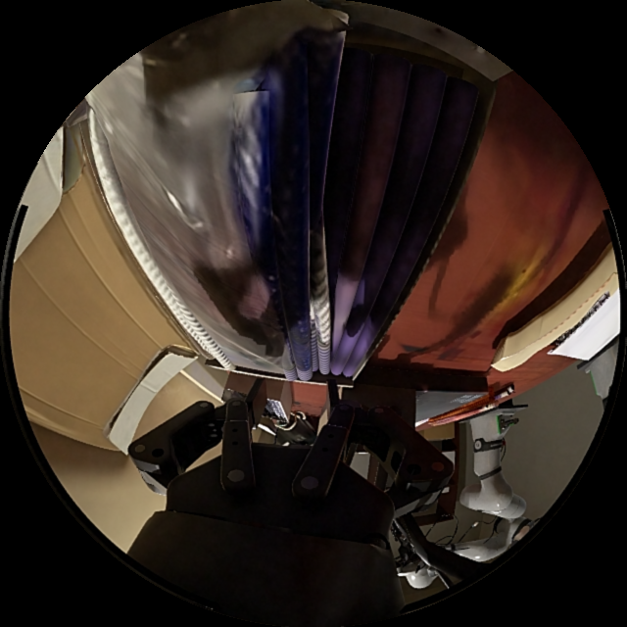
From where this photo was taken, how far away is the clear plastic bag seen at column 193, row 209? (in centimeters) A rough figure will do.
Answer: Approx. 6cm.
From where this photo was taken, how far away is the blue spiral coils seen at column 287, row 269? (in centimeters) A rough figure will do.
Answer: Approx. 10cm.
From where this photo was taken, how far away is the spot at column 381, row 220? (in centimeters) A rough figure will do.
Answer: Approx. 10cm.
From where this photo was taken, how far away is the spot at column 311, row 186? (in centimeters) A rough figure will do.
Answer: Approx. 7cm.
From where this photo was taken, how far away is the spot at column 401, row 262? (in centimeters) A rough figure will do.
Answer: Approx. 11cm.
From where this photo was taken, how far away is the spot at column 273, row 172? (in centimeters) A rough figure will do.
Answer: Approx. 6cm.
